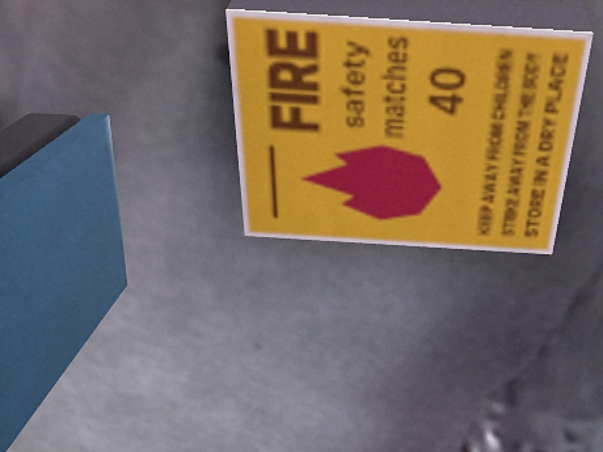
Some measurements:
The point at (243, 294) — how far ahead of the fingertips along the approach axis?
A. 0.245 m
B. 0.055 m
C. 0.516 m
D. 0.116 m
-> B
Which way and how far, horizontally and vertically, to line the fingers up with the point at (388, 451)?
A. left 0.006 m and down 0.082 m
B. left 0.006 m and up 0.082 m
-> A
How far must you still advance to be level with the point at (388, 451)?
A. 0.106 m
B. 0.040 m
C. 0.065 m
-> C
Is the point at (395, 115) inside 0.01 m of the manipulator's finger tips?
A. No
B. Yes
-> A
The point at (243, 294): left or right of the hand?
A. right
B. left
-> B
